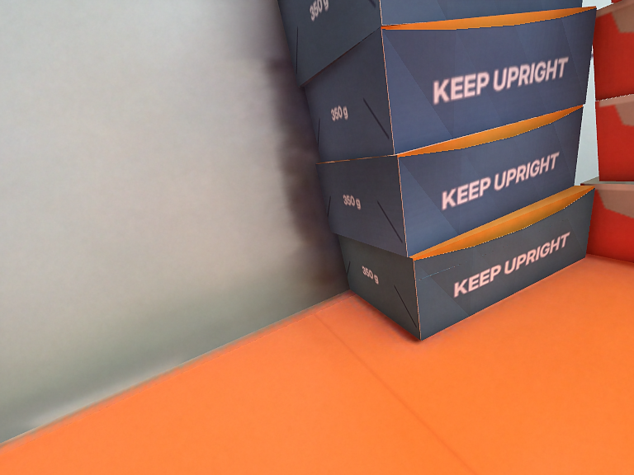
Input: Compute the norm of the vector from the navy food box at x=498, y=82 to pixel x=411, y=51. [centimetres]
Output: 6.5 cm
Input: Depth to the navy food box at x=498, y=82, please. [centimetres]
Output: 17.8 cm
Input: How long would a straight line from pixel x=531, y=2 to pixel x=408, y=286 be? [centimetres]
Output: 18.7 cm
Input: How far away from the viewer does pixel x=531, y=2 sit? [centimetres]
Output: 18.2 cm
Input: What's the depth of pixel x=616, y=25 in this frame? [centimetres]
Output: 20.5 cm
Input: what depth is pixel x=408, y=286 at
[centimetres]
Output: 19.1 cm
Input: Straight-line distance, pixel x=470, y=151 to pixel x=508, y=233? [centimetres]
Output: 6.3 cm
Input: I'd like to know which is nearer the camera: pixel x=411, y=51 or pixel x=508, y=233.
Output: pixel x=411, y=51
